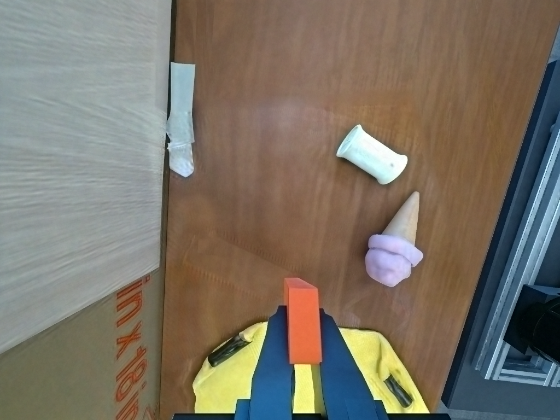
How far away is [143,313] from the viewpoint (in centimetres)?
16.9

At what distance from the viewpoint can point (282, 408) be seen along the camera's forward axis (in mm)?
59

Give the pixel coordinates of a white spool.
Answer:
[361,146]

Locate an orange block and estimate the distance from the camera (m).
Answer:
(305, 294), 0.078 m

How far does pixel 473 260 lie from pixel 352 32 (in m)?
0.255

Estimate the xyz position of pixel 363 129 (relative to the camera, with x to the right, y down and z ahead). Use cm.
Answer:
(7.9, -7.6, 16.8)

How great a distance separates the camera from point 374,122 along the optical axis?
0.549 ft

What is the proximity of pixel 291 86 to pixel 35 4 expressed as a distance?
0.480 feet

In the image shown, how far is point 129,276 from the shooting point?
0.480ft

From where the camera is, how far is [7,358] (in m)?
0.087

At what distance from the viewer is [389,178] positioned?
0.151 metres

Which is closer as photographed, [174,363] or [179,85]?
[179,85]

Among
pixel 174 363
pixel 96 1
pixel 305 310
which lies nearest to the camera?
pixel 305 310

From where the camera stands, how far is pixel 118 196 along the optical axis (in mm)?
128

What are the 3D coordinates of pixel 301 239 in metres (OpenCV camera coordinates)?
(0.022, 0.030, 0.183)

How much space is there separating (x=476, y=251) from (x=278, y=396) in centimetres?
24.4

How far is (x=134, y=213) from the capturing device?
142mm

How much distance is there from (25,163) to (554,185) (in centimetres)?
48.0

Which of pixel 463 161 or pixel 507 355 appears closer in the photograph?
pixel 463 161
